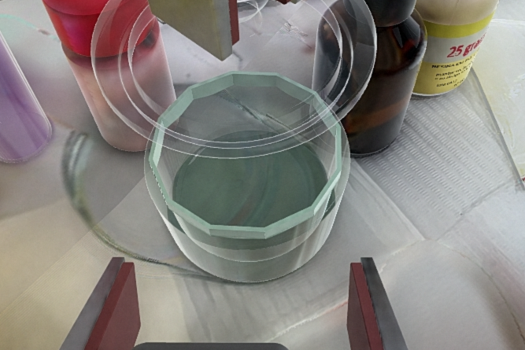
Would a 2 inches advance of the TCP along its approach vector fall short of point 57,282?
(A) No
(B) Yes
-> A
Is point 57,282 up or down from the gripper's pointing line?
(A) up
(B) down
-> B
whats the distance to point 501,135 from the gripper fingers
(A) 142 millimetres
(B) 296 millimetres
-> A
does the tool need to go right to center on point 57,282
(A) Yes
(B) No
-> B
